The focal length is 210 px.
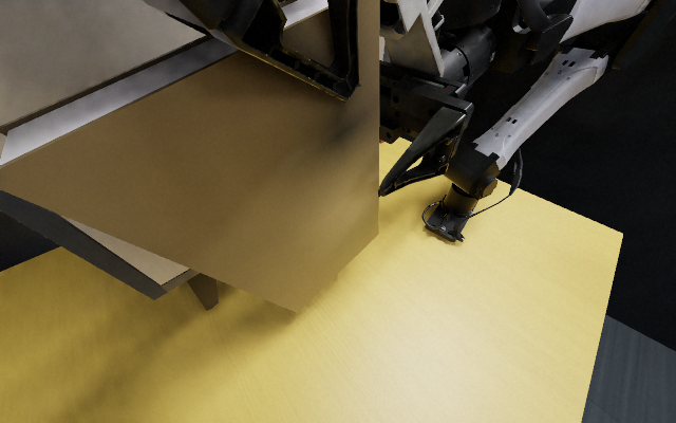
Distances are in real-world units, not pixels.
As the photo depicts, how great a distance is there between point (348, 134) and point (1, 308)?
668mm

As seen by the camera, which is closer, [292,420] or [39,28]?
[39,28]

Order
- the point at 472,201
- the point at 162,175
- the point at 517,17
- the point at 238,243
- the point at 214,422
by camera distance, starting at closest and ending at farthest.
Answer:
the point at 162,175 < the point at 238,243 < the point at 517,17 < the point at 214,422 < the point at 472,201

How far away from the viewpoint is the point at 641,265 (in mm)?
858

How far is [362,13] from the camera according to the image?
102 mm

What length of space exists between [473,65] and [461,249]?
0.346 meters

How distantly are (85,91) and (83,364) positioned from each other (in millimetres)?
447

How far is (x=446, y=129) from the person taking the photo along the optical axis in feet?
0.491

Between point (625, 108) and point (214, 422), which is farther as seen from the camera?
point (625, 108)

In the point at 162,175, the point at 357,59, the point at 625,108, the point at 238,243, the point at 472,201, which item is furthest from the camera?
the point at 625,108

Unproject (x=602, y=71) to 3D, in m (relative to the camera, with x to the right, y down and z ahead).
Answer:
(0.412, -0.218, 0.326)

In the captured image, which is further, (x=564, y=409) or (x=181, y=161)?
(x=564, y=409)

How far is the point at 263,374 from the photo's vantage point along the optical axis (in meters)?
0.297

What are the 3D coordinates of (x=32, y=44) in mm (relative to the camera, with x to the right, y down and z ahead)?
(-167, -91, 114)

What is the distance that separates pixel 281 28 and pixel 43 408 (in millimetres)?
529

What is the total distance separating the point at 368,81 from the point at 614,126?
1.093 metres

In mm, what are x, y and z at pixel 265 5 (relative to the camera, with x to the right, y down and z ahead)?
(-21, -61, 62)

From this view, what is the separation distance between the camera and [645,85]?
61.7 centimetres

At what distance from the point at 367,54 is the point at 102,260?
0.279 m

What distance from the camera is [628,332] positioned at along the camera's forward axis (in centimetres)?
99.2

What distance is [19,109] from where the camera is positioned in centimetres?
12.2

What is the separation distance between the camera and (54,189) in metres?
0.066

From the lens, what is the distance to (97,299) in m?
0.372
